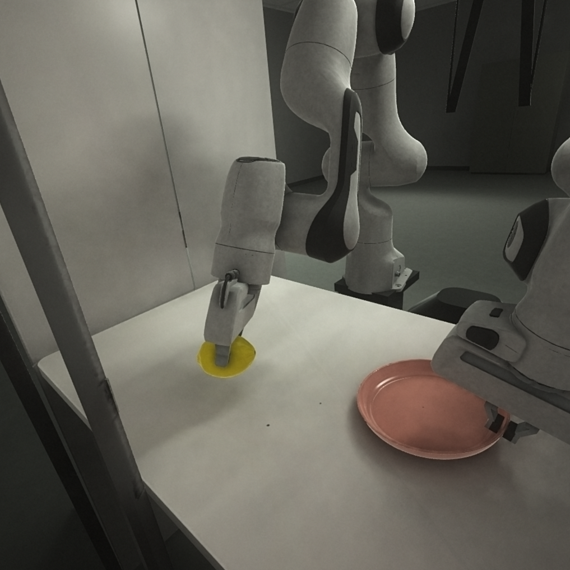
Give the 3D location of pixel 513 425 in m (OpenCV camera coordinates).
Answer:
(0.276, 0.169, 0.436)

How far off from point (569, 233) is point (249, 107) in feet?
3.032

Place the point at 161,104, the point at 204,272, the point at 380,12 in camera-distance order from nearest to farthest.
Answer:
1. the point at 380,12
2. the point at 161,104
3. the point at 204,272

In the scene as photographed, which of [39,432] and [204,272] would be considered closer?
[39,432]

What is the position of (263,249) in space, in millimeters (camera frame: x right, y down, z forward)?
(-29, -49, 498)

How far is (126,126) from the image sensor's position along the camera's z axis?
2.541 feet

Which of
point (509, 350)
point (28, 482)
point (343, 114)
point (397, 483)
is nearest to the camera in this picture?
point (509, 350)

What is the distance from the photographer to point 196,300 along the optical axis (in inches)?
37.05

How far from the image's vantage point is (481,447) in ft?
1.364

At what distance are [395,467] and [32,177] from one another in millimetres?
488

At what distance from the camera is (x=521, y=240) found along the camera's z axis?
1.245ft

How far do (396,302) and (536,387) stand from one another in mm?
680

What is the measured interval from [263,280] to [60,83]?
0.560 metres

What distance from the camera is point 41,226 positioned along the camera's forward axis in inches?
12.09

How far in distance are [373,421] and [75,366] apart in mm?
377

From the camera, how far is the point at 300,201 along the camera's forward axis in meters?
0.540

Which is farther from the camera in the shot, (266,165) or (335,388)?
(335,388)

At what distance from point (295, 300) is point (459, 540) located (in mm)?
592

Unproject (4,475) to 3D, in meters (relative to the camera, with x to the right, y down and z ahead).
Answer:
(-1.090, 0.738, 1.401)

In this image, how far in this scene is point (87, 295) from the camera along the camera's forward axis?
0.791 m

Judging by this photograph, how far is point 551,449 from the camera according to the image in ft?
1.477

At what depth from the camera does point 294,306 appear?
2.831ft
